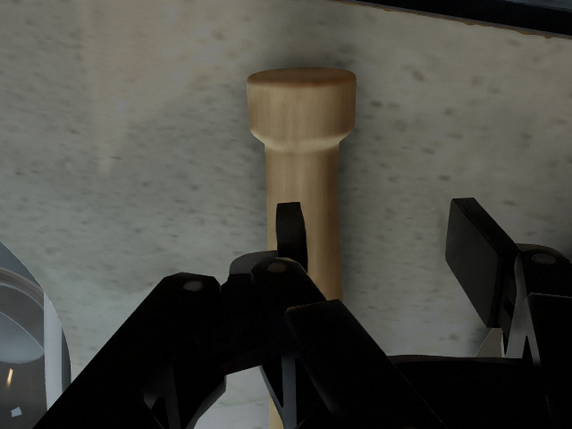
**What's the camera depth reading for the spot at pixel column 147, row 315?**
10.9 centimeters

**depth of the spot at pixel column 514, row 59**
21.7 centimeters

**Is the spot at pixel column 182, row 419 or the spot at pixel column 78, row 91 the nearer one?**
the spot at pixel column 182, row 419

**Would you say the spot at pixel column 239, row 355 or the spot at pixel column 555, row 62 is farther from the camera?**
the spot at pixel column 555, row 62

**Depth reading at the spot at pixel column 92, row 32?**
21.7 centimeters

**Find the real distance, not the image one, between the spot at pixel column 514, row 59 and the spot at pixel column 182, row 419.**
18.2 centimeters

